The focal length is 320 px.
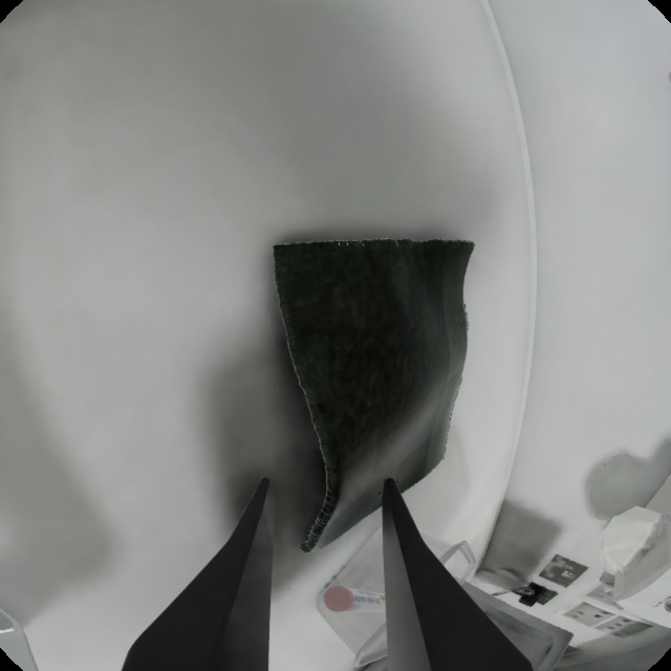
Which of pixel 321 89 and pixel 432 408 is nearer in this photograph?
pixel 321 89

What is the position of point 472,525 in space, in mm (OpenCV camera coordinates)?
(205, 285, 383)

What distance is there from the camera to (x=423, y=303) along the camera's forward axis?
5.36 inches

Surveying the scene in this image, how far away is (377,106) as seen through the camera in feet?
0.354

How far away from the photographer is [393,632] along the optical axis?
66 mm

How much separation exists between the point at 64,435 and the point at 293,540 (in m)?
0.112

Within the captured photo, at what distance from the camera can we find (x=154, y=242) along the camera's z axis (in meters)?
0.070

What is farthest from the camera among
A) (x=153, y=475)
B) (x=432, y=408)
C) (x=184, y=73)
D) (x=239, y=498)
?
(x=432, y=408)

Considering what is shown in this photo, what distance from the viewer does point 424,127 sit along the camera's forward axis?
0.129 meters

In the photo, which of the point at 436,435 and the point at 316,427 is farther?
the point at 436,435

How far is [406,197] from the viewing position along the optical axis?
0.427 ft

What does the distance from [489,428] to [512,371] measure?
0.214ft

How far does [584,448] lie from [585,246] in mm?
269

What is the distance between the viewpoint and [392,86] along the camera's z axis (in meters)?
0.111

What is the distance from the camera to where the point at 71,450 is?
6.2 centimetres

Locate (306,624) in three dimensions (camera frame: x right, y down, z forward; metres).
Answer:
(-0.021, 0.207, 0.159)

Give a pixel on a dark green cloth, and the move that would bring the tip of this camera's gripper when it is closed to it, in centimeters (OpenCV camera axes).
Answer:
(395,303), offset (2.6, -6.5, 2.2)

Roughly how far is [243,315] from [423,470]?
15.1 cm
